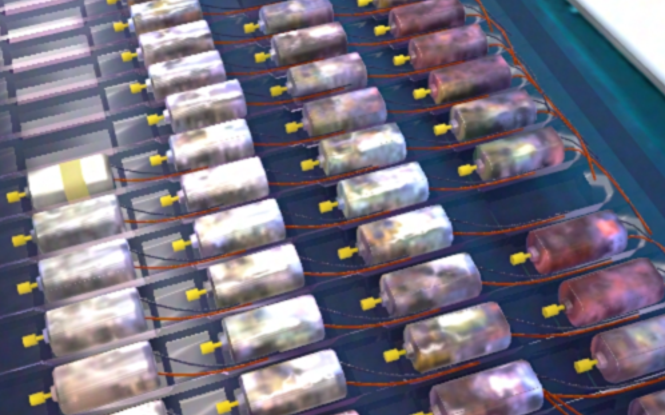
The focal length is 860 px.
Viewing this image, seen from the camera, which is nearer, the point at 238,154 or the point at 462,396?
the point at 462,396

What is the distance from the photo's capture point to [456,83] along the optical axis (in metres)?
0.259

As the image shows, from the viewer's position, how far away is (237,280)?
0.212 meters

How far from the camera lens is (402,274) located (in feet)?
0.697

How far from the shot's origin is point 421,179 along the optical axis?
23.3 cm

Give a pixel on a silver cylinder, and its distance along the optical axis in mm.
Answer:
[47, 188], 236 mm

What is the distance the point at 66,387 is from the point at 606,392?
0.122 meters

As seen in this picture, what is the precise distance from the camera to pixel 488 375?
0.193 metres

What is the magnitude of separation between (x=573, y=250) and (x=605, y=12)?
0.144m

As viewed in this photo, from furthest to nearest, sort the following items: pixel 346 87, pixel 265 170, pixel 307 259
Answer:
pixel 346 87 → pixel 265 170 → pixel 307 259

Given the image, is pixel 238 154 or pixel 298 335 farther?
pixel 238 154

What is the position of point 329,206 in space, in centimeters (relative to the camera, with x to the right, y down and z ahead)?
(-0.1, 0.0, 23.3)

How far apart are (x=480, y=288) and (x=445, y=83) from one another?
0.238 ft

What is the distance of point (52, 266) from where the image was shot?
21.7 cm

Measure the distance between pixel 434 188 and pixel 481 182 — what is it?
1.3cm

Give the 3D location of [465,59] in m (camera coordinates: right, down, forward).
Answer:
(0.041, -0.046, 0.270)

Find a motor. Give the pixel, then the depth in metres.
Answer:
(410, 228), 0.222 metres

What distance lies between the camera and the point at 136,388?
0.650ft

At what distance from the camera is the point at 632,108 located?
0.297 metres
